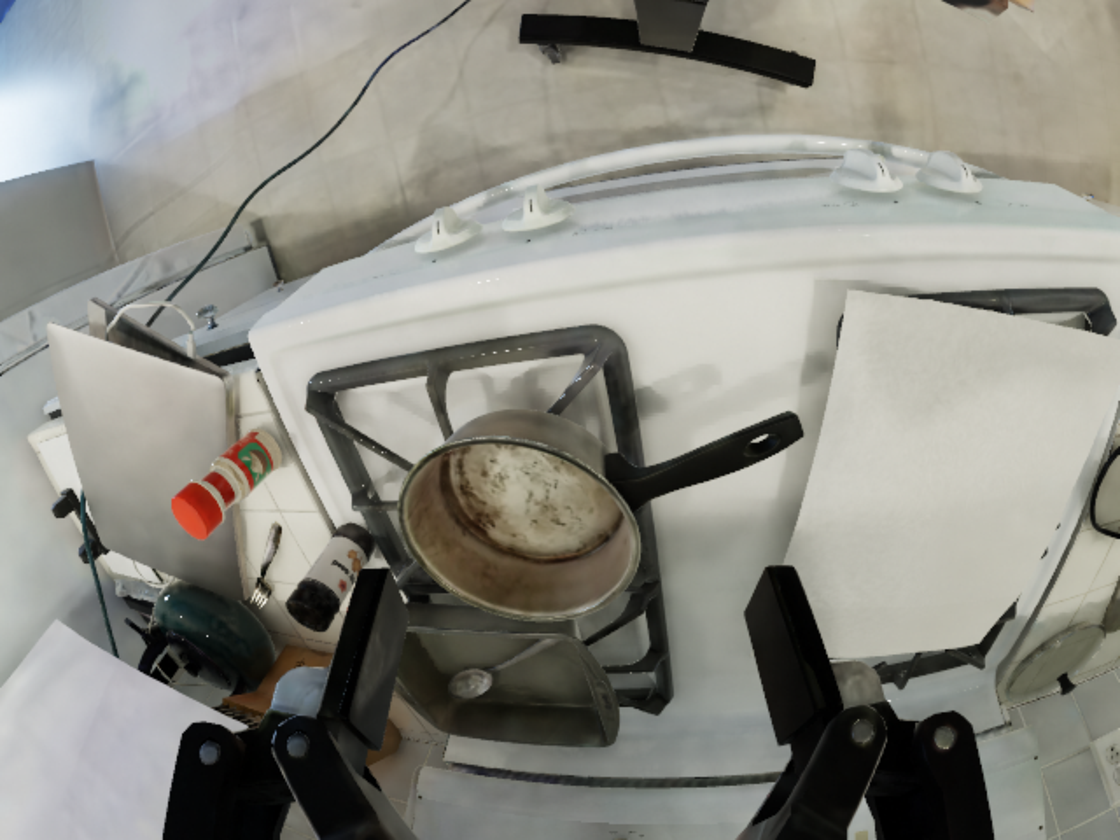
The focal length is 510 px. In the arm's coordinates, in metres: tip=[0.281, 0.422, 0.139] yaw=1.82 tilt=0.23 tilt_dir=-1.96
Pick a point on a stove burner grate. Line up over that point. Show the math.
Stove burner grate: pixel (441, 361)
Where the gripper would land: (631, 302)
Error right in the picture ≈ -0.128 m
Error up in the picture ≈ -0.045 m
Picture right, in the arm's axes = (cos(yaw), sin(yaw)) = (cos(1.82), sin(1.82)) = (-0.247, 0.969)
Picture up, in the arm's axes = (-sin(yaw), cos(yaw)) = (-0.969, -0.247)
Move = error right · picture right + error up · picture up = -0.128 · (-0.247, 0.969) + (-0.045) · (-0.969, -0.247) = (0.075, -0.113) m
New position = tip + move = (0.281, 0.422) + (0.075, -0.113) = (0.356, 0.309) m
Distance to move = √(0.075² + (-0.113)²) = 0.136 m
Lined up before moving (within 0.02 m)? 0.136 ≥ 0.02, so no
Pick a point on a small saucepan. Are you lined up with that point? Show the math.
Small saucepan: pixel (511, 550)
Where the gripper would land: (631, 302)
Error right in the picture ≈ -0.080 m
Error up in the picture ≈ -0.198 m
Picture right, in the arm's axes = (cos(yaw), sin(yaw)) = (cos(1.82), sin(1.82)) = (-0.247, 0.969)
Picture up, in the arm's axes = (-sin(yaw), cos(yaw)) = (-0.969, -0.247)
Move = error right · picture right + error up · picture up = -0.080 · (-0.247, 0.969) + (-0.198) · (-0.969, -0.247) = (0.212, -0.029) m
New position = tip + move = (0.281, 0.422) + (0.212, -0.029) = (0.493, 0.393) m
Distance to move = √(0.212² + (-0.029)²) = 0.214 m
Lined up (within 0.02 m)? 0.214 ≥ 0.02, so no
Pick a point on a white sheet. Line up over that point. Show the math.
White sheet: pixel (972, 499)
Where the gripper would land: (631, 302)
Error right in the picture ≈ 0.284 m
Error up in the picture ≈ -0.113 m
Picture right, in the arm's axes = (cos(yaw), sin(yaw)) = (cos(1.82), sin(1.82)) = (-0.247, 0.969)
Picture up, in the arm's axes = (-sin(yaw), cos(yaw)) = (-0.969, -0.247)
Move = error right · picture right + error up · picture up = 0.284 · (-0.247, 0.969) + (-0.113) · (-0.969, -0.247) = (0.039, 0.303) m
New position = tip + move = (0.281, 0.422) + (0.039, 0.303) = (0.320, 0.725) m
Distance to move = √(0.039² + 0.303²) = 0.305 m
Lined up before moving (within 0.02 m)? 0.305 ≥ 0.02, so no
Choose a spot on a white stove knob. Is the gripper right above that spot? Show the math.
White stove knob: pixel (959, 175)
Where the gripper would land: (631, 302)
Error right in the picture ≈ 0.243 m
Error up in the picture ≈ 0.118 m
Picture right, in the arm's axes = (cos(yaw), sin(yaw)) = (cos(1.82), sin(1.82)) = (-0.247, 0.969)
Picture up, in the arm's axes = (-sin(yaw), cos(yaw)) = (-0.969, -0.247)
Move = error right · picture right + error up · picture up = 0.243 · (-0.247, 0.969) + 0.118 · (-0.969, -0.247) = (-0.174, 0.206) m
New position = tip + move = (0.281, 0.422) + (-0.174, 0.206) = (0.107, 0.628) m
Distance to move = √((-0.174)² + 0.206²) = 0.270 m
Lined up (within 0.02 m)? 0.270 ≥ 0.02, so no
